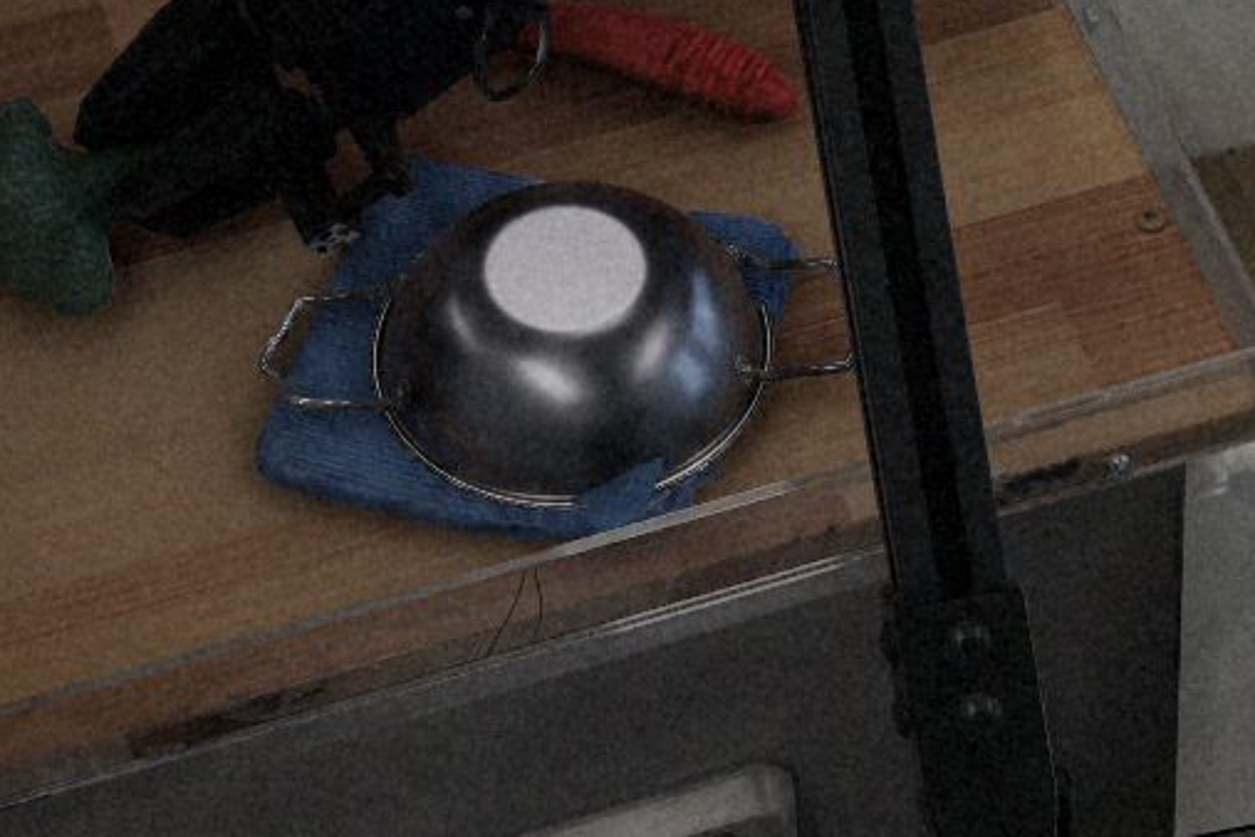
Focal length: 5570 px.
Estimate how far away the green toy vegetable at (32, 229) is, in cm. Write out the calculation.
True size ≈ 3.8 cm
Edges: (11, 294), (61, 145)
Apparent size = √((61 − 11)² + (294 − 145)²) = 157 px
Distance = focal length × true size ÷ apparent size = 5570 × 3.8 ÷ 157 = 134.8 cm
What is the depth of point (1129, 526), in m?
1.383
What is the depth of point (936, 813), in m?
1.040
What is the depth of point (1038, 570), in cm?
138.5
